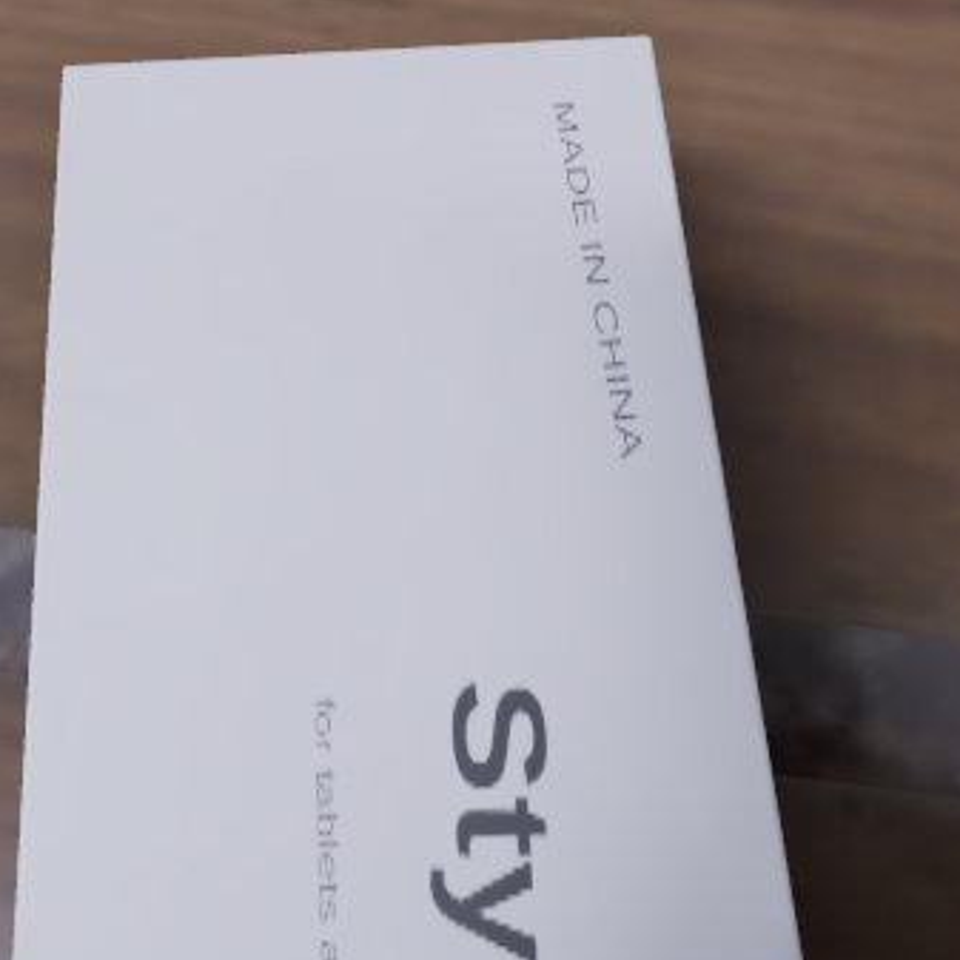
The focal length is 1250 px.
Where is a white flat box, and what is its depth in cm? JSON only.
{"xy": [511, 599], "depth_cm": 10.1}
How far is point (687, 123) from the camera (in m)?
0.17
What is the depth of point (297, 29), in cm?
18.3
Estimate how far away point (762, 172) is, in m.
0.17
